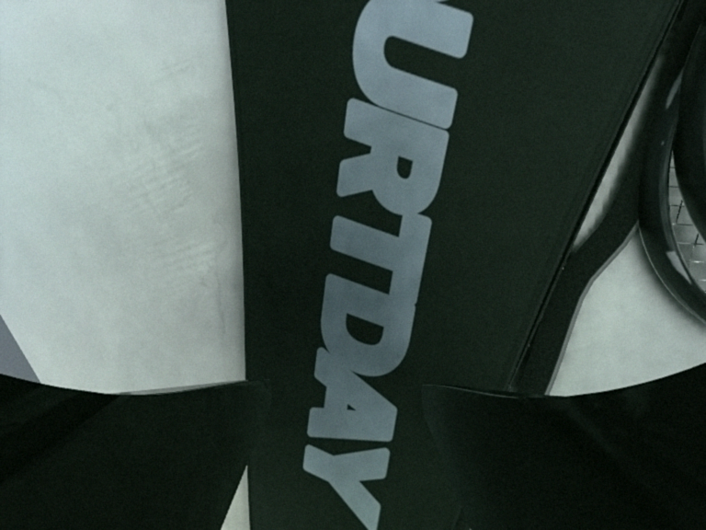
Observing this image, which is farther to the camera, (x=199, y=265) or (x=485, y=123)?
(x=199, y=265)

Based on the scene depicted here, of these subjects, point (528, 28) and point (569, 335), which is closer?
point (528, 28)

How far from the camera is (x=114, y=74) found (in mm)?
109

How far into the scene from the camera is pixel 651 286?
0.104 metres

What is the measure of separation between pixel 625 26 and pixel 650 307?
5.10 inches

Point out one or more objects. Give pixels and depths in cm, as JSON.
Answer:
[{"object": "black badminton racket", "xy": [665, 259], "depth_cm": 9.5}]

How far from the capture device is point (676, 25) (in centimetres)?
8.9

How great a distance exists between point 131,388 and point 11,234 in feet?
0.396

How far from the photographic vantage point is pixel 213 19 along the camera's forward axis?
10.2 cm

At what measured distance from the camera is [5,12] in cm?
10.9

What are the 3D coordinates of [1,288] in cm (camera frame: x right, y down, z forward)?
(-22.9, 1.5, 13.3)

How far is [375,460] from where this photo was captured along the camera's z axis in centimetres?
11.5

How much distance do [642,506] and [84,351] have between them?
0.791 ft

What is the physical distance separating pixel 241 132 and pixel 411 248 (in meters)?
0.104

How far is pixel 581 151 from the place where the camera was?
93mm

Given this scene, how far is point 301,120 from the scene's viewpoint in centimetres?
9.9

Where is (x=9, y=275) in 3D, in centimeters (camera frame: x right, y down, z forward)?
(-22.0, 0.7, 13.1)
